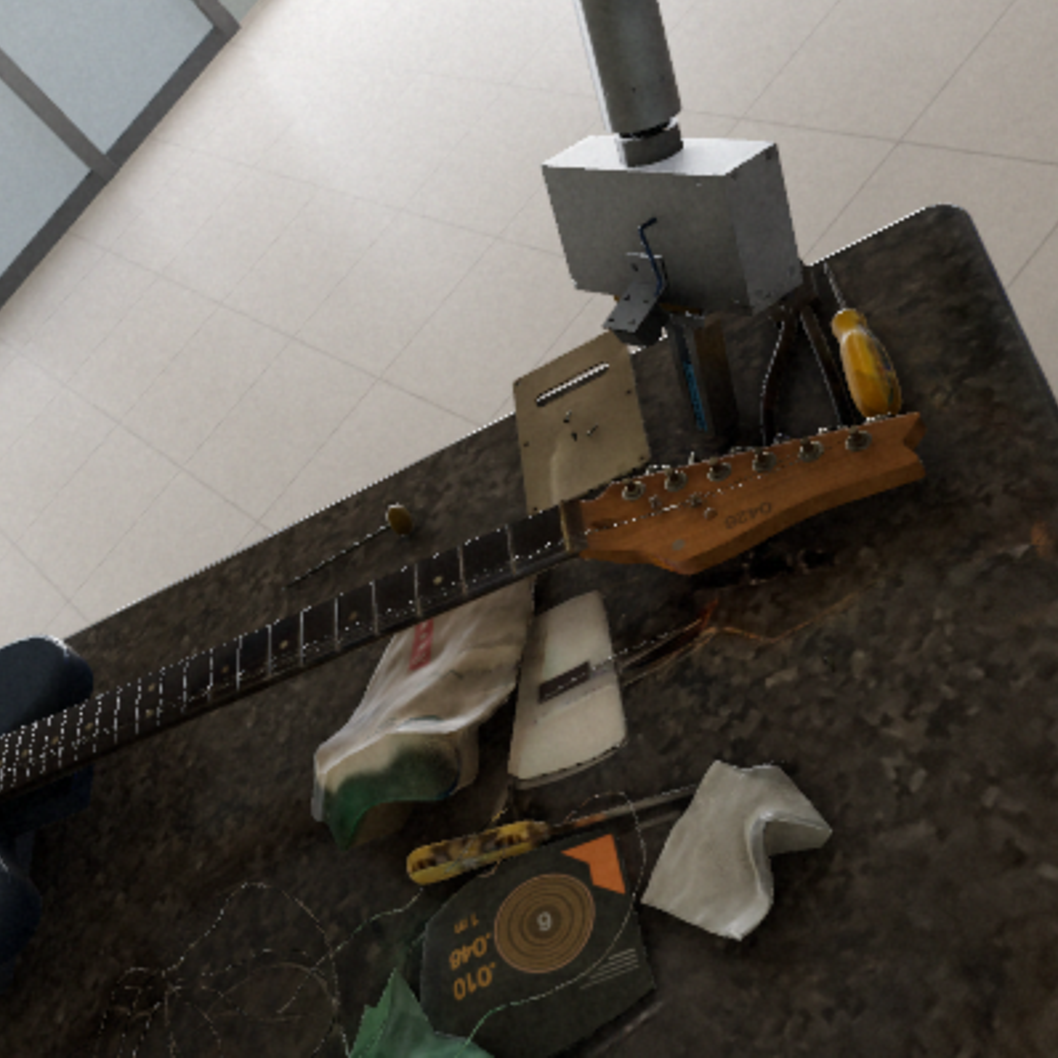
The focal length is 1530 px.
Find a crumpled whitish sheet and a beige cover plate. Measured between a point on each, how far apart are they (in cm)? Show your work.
Crumpled whitish sheet: pixel (697, 875), depth: about 75.4 cm
Beige cover plate: pixel (604, 461), depth: about 98.8 cm
Offset in the image plane: about 21.5 cm
Depth offset = 98.8 - 75.4 = 23.4 cm
Distance = sqrt(offset in the image plane^2 + depth offset^2) = sqrt(21.5^2 + 23.4^2) = 31.8 cm
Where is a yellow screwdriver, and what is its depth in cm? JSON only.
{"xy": [426, 862], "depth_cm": 85.9}
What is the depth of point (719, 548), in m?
0.834
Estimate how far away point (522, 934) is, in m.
0.798
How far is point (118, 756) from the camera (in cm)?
113.0
